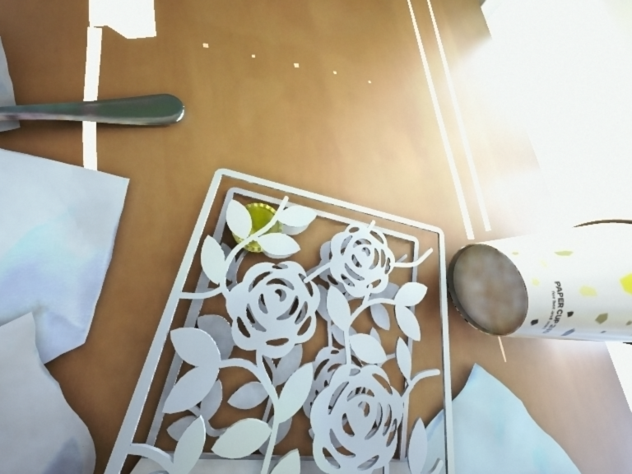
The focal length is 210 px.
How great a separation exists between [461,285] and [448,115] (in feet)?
0.55

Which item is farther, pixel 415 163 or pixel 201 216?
pixel 415 163

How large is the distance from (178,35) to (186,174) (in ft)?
0.37

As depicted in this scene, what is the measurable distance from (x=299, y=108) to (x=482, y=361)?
0.813 ft

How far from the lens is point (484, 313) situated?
14.3 cm

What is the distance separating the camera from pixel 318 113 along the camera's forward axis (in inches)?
6.87

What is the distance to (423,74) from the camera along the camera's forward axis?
21.3 cm

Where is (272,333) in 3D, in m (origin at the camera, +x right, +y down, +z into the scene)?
(-0.021, 0.047, 0.102)

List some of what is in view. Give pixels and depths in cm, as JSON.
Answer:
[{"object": "white box", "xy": [216, 357], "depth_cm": 9.4}, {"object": "paper cup", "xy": [531, 271], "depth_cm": 11.5}, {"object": "silver spoon", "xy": [168, 112], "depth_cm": 14.2}]

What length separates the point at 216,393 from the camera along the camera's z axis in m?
0.12

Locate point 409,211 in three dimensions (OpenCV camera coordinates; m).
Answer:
(0.078, -0.022, 0.176)

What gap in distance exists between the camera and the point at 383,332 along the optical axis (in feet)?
0.49

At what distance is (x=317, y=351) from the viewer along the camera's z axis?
0.14m

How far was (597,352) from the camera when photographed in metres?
0.19

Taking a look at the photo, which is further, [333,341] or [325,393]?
[333,341]

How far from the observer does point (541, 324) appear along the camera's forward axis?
0.378ft

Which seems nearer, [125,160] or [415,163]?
[125,160]

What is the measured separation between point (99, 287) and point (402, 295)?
0.559 feet
